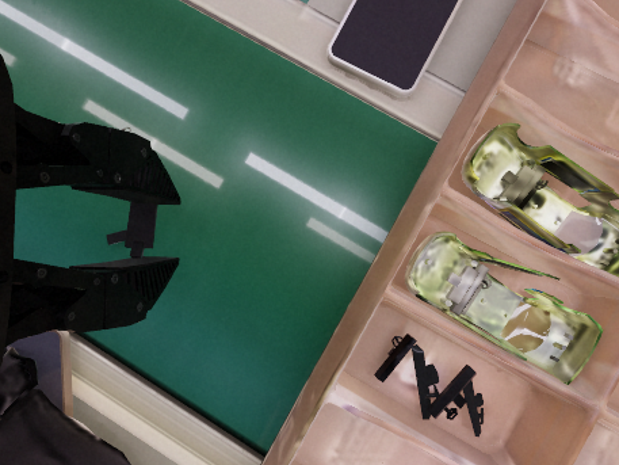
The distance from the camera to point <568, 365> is 9.0 inches.
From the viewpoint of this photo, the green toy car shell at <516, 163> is 9.6 inches away.
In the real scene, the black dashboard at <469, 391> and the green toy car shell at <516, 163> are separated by 6.9 inches, point to point.
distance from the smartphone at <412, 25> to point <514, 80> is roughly 3.6 inches
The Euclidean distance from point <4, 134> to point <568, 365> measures 12.6 inches.
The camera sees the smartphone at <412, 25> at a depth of 9.7 inches.
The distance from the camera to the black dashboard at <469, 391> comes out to 9.4 inches.
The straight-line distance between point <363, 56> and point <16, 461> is 15.4 inches.
